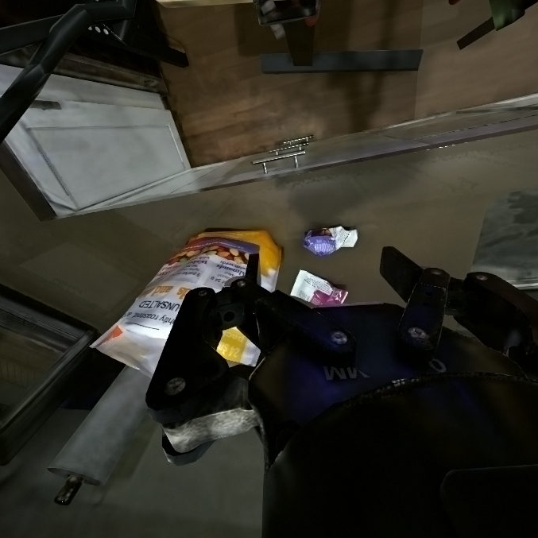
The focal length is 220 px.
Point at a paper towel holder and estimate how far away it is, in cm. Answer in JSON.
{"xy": [76, 481], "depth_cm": 48.2}
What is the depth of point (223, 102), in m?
1.148
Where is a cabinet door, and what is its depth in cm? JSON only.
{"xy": [77, 138], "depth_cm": 65.0}
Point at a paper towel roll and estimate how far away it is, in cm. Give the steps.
Position in the image: (124, 399)
Edge pixels: (87, 414), (127, 445)
Apparent span = sqrt((127 - 87)**2 + (445 - 414)**2) = 51 px
True span ~ 12.5 cm
Depth = focal length * true span / apparent span = 220 * 12.5 / 51 = 53.9 cm
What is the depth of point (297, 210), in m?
0.438
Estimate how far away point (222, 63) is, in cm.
106.9
